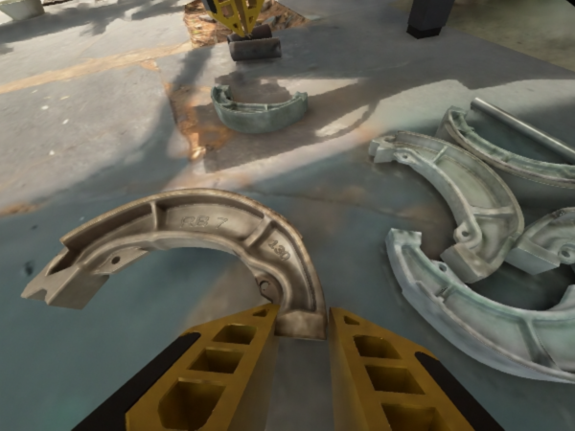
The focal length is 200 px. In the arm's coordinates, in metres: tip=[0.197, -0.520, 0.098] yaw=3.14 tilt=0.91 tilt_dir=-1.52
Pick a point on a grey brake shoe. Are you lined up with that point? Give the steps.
Grey brake shoe: pixel (481, 209)
Spot straight below the gripper: (309, 322)
Offset right in the image ≈ 0.111 m
Offset up in the image ≈ 0.070 m
Image right, in the arm's axes = (cos(yaw), sin(yaw)) = (cos(3.14), sin(3.14)) = (-1.000, 0.002)
Image up, in the arm's axes = (-sin(yaw), cos(yaw)) = (-0.002, -1.000)
Move = offset right · image right + offset up · image up = 0.111 · (-1.000, 0.002) + 0.070 · (-0.002, -1.000) = (-0.111, -0.070) m
Goal = tip + move = (0.197, -0.520) + (-0.111, -0.070) = (0.086, -0.590) m
Distance to move = √((-0.111)² + (-0.070)²) = 0.131 m
Lined up (within 0.02 m)? 0.131 ≥ 0.02, so no
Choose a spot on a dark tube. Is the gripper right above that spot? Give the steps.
Dark tube: pixel (270, 47)
Spot straight below the gripper: (309, 322)
Offset right in the image ≈ -0.076 m
Offset up in the image ≈ 0.374 m
Image right, in the arm's axes = (cos(yaw), sin(yaw)) = (cos(3.14), sin(3.14)) = (-1.000, 0.002)
Image up, in the arm's axes = (-sin(yaw), cos(yaw)) = (-0.002, -1.000)
Move = offset right · image right + offset up · image up = -0.076 · (-1.000, 0.002) + 0.374 · (-0.002, -1.000) = (0.075, -0.374) m
Goal = tip + move = (0.197, -0.520) + (0.075, -0.374) = (0.272, -0.894) m
Distance to move = √(0.075² + (-0.374)²) = 0.381 m
Lined up (within 0.02 m)? 0.381 ≥ 0.02, so no
